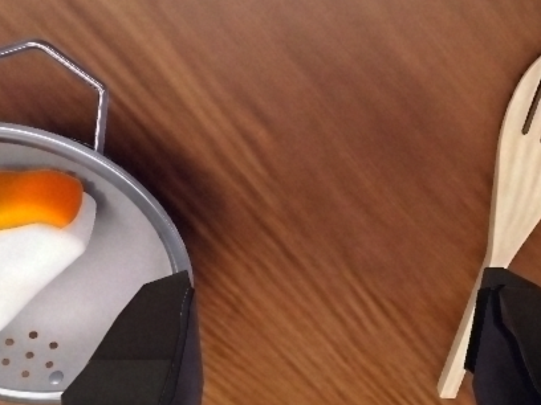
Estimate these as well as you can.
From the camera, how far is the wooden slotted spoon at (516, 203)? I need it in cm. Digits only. 21.2
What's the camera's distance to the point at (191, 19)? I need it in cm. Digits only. 18.8
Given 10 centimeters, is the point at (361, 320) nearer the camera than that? No
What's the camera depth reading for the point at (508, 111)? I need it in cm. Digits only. 19.6
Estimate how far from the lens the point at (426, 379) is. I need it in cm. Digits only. 26.0
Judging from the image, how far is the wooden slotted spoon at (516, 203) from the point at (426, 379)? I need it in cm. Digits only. 8.7
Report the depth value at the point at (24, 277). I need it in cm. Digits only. 18.3
